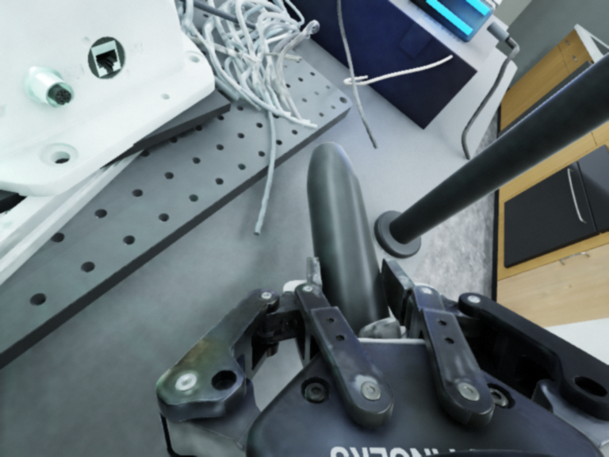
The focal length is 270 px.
Relative to the camera, the spot at pixel (545, 307) sits at a depth of 126.2 centimeters.
The spot at pixel (204, 244) has a depth from the camera of 20.3 centimeters.
The depth of the spot at pixel (105, 337) is 15.7 centimeters.
The range from the camera to the spot at pixel (51, 376) is 14.2 centimeters.
Relative to the camera, the spot at pixel (255, 190) sits at a depth of 24.2 centimeters.
